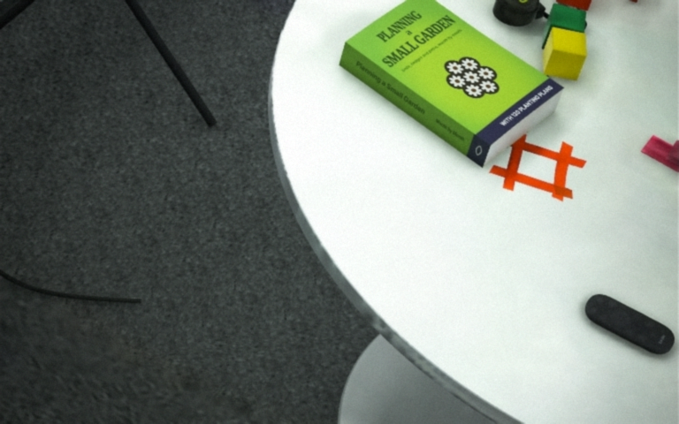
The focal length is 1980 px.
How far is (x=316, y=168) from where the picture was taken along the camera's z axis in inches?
102.06

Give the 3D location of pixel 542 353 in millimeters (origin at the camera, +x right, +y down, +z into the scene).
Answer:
(250, 175, 2449)

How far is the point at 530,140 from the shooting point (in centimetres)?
271.9

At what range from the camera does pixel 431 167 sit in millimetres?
2640

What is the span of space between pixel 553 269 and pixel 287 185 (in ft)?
1.18

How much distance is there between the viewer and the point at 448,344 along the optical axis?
2427 millimetres

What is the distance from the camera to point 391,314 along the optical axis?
2442 millimetres

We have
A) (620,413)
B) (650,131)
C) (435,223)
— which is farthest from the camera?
(650,131)

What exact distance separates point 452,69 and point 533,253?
308mm

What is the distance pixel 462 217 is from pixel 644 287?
0.823ft

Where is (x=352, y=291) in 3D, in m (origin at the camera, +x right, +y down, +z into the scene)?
(0.016, 0.098, 2.464)

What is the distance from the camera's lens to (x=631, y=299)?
254.7 centimetres

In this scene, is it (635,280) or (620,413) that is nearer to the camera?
(620,413)

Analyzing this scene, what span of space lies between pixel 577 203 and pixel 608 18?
1.343ft

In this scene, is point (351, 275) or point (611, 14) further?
point (611, 14)

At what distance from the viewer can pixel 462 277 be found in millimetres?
2511

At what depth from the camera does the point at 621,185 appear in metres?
2.69
